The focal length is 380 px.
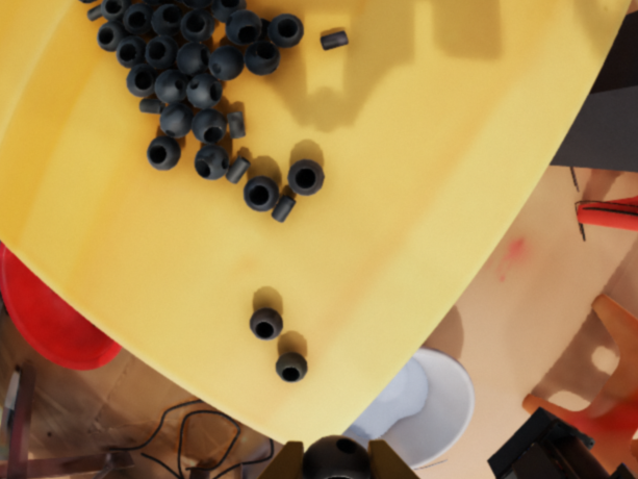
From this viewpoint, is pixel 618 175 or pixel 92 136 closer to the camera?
pixel 92 136

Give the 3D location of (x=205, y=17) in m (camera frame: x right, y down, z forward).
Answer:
(-0.056, -0.107, 0.158)

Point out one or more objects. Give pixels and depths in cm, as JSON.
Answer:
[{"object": "white round container", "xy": [449, 425], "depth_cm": 66.6}, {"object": "black bead", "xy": [323, 469], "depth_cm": 7.8}]

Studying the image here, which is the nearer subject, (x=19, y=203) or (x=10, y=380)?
(x=19, y=203)

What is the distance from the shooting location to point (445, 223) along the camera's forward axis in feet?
0.642

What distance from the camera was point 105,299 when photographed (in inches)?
8.07

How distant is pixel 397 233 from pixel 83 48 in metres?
0.211

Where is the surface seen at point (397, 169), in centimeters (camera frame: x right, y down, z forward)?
(4.0, -3.6, 19.0)

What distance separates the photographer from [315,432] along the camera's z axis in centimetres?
22.4

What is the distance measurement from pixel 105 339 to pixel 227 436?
36.0 cm

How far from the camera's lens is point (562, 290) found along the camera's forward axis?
0.734 m

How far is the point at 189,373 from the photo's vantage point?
0.704 feet

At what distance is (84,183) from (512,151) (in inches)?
9.58

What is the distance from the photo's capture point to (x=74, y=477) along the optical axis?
0.866 metres

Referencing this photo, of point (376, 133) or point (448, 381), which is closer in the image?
point (376, 133)

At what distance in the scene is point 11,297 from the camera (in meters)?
0.622

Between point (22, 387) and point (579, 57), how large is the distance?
113.8 cm

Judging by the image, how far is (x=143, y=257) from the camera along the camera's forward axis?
0.199 metres
